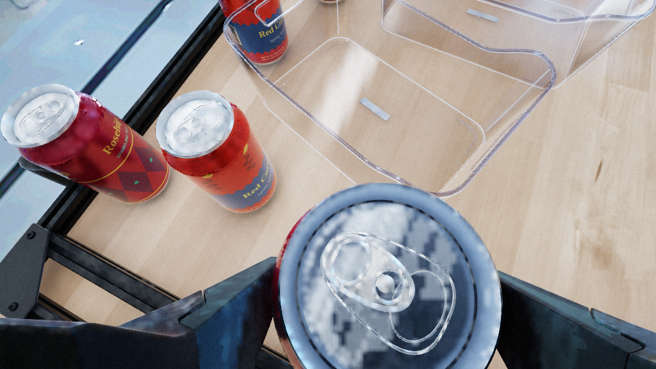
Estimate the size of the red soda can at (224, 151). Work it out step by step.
True size ~ 11.8 cm
Opposite edges: (165, 106), (274, 190)
Size in the image = sqrt((274 - 165)**2 + (190 - 106)**2) = 138 px
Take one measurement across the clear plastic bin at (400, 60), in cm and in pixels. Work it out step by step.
True size ~ 26.9 cm
Opposite edges: (223, 34), (507, 140)
Size in the image = sqrt((507 - 223)**2 + (140 - 34)**2) = 303 px
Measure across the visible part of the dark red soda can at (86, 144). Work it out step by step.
True size ~ 6.6 cm
Opposite edges: (71, 180), (104, 106)
Size in the image = sqrt((104 - 71)**2 + (180 - 106)**2) = 81 px
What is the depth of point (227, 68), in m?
0.38
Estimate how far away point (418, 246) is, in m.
0.08
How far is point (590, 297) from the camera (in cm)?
25.5
